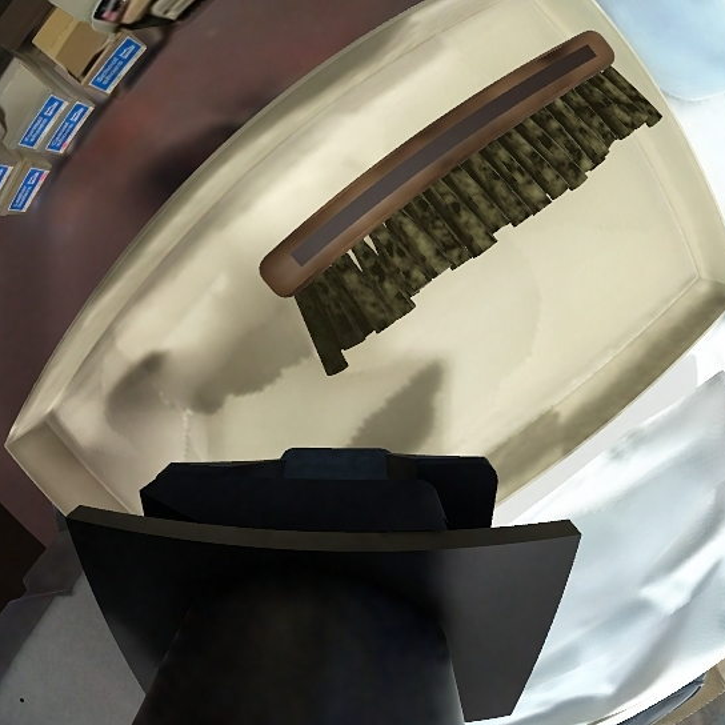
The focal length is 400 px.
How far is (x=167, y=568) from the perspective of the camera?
0.204 ft

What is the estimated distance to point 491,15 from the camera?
113mm

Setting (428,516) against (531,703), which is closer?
(428,516)

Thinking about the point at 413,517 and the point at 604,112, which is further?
the point at 604,112

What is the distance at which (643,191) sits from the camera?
13.4 centimetres

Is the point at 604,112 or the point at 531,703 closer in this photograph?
the point at 604,112

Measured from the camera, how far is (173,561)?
0.062 metres

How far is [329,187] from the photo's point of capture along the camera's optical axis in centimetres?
13.8

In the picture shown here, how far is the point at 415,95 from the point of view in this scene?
0.126 m

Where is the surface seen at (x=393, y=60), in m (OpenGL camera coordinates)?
(0.012, 0.116, -0.121)

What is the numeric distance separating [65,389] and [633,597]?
0.969 ft

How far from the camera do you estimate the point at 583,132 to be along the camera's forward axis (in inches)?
3.79

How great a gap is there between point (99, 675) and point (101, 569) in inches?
14.94

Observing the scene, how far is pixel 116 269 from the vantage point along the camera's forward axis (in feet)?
0.383

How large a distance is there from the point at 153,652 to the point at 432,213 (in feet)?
0.448

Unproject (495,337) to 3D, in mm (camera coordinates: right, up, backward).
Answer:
(54, 10, -156)

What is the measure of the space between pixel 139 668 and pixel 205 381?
116 mm
